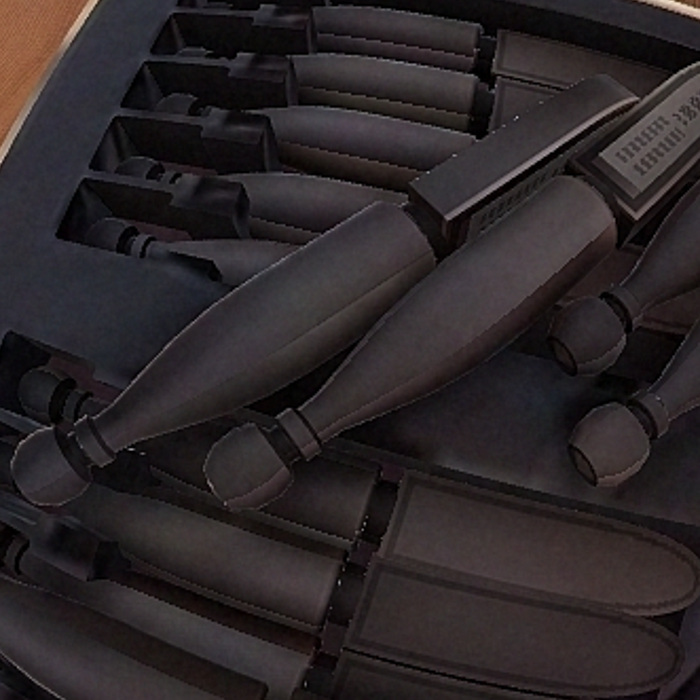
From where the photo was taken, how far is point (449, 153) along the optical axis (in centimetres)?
7.7

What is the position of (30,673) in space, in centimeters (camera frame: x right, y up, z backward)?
(-3.2, -3.6, -5.0)

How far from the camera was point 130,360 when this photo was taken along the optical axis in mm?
67

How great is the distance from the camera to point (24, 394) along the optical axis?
0.072 m

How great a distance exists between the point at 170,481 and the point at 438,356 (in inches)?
1.42

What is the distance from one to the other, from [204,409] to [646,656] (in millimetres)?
59

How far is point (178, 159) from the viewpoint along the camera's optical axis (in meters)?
0.087

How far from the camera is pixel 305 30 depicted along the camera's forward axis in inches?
3.21

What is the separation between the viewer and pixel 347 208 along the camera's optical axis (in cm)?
7.5

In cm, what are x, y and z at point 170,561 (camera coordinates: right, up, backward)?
(-2.0, -2.5, -6.4)

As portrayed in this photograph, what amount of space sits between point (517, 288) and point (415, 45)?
49 millimetres

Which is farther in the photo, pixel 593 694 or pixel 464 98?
pixel 464 98

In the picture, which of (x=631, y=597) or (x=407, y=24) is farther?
(x=407, y=24)

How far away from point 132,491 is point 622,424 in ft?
0.178

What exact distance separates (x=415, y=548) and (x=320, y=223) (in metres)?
0.042

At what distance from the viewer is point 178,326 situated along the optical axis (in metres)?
0.068

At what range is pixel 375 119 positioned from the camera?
7.9cm

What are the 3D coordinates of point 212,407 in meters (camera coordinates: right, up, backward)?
(-0.013, -0.006, -0.056)

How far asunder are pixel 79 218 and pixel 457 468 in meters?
0.061

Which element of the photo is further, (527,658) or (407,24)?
(407,24)

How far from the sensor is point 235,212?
0.073 meters
